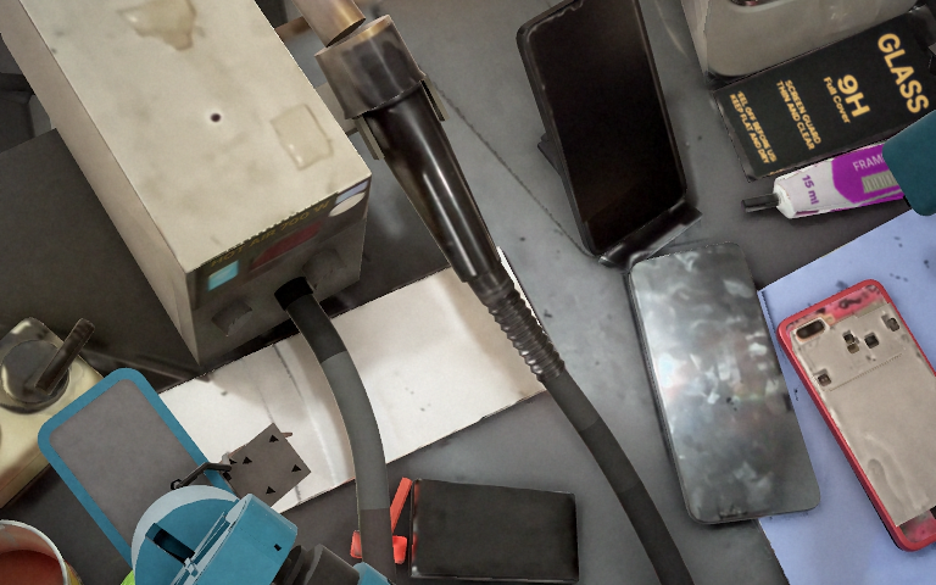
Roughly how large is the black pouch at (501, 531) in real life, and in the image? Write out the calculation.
True size: about 9.3 cm
Opposite edges: (409, 528), (577, 534)
Size in the image = sqrt((577 - 409)^2 + (534 - 528)^2) = 168 px
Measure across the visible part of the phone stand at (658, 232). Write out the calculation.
True size: about 6.3 cm
Opposite edges: (610, 267), (694, 207)
Size in the image = sqrt((694 - 610)^2 + (267 - 207)^2) = 103 px
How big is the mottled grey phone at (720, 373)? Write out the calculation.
True size: about 16.0 cm
Opposite edges: (689, 249), (757, 517)
Size in the image = sqrt((757 - 689)^2 + (517 - 249)^2) = 276 px
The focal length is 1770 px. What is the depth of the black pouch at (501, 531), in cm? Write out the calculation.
Distance = focal length * true size / size in the image = 1770 * 9.3 / 168 = 98.0 cm
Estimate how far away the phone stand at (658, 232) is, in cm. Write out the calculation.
Distance = focal length * true size / size in the image = 1770 * 6.3 / 103 = 108.3 cm
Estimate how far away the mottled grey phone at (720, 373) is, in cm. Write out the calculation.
Distance = focal length * true size / size in the image = 1770 * 16.0 / 276 = 102.6 cm
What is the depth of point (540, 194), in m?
1.050
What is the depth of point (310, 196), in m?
0.863
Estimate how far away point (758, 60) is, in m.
1.076
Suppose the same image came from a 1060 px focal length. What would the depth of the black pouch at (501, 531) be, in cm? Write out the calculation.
Distance = focal length * true size / size in the image = 1060 * 9.3 / 168 = 58.7 cm
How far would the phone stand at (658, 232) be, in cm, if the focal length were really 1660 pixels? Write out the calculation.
Distance = focal length * true size / size in the image = 1660 * 6.3 / 103 = 101.5 cm
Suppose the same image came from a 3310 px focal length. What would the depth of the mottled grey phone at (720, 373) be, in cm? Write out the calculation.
Distance = focal length * true size / size in the image = 3310 * 16.0 / 276 = 191.9 cm
